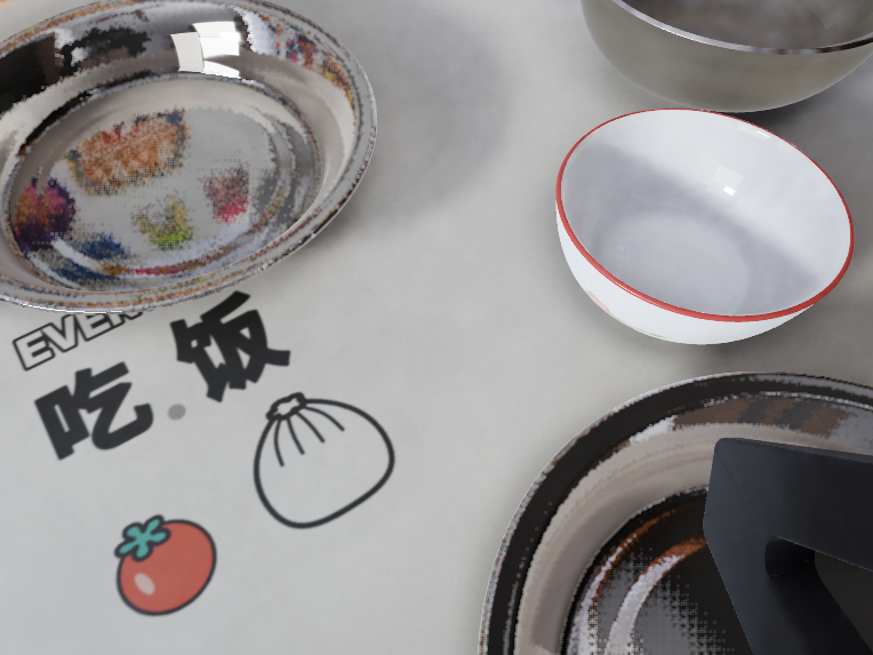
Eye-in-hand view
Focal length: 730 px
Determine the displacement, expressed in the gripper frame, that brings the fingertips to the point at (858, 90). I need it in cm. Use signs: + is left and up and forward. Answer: (-20.2, 5.0, 22.4)
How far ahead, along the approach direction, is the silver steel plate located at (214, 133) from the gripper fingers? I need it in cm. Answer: 21.0
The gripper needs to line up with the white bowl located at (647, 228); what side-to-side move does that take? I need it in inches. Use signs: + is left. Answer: -3.9
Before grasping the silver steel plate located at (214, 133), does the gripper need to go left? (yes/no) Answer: Yes.
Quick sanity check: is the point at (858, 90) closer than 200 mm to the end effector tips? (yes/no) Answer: No.
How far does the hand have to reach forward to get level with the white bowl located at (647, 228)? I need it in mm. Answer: 163
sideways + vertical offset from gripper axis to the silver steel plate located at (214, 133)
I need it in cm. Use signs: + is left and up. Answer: (5.7, 3.5)
